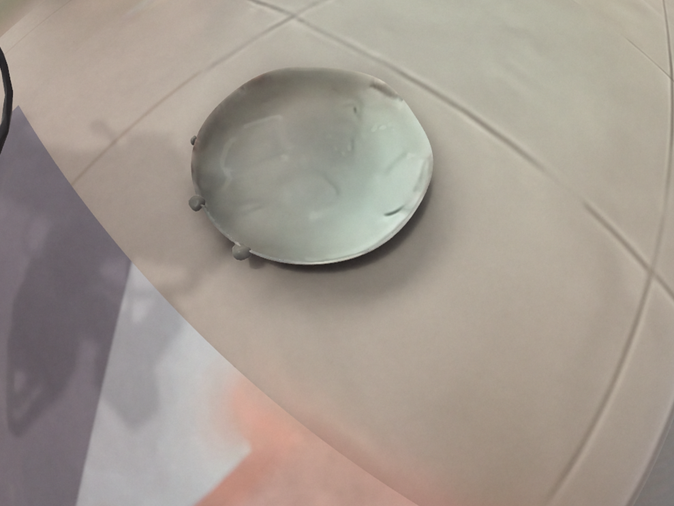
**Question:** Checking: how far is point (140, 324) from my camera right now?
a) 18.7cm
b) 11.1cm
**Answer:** a)

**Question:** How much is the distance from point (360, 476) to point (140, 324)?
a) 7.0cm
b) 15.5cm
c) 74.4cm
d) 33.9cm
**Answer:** b)

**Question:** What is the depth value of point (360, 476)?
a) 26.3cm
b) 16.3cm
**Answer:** b)

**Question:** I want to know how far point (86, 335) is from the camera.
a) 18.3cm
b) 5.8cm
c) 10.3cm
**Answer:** a)

